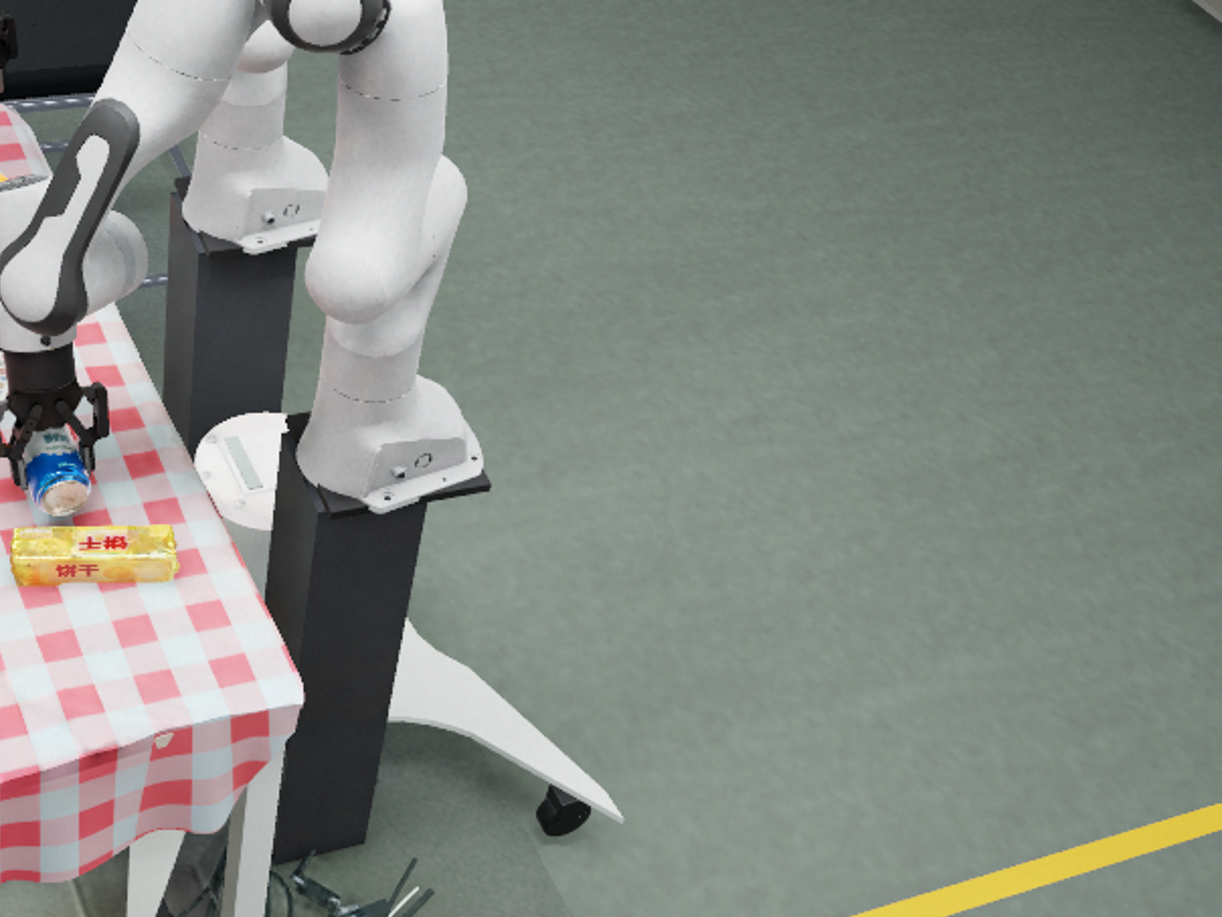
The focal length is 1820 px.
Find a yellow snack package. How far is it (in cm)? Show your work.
Location: (39, 559)
Opposite edges: (10, 557), (177, 554)
Size in the image = √((177 − 10)² + (557 − 554)²) = 167 px
Real size ≈ 17.7 cm
Distance = focal length × real size / size in the image = 1820 × 17.7 / 167 = 192.9 cm
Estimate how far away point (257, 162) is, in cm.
238.9
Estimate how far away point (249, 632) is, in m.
1.967
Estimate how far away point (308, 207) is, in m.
2.473
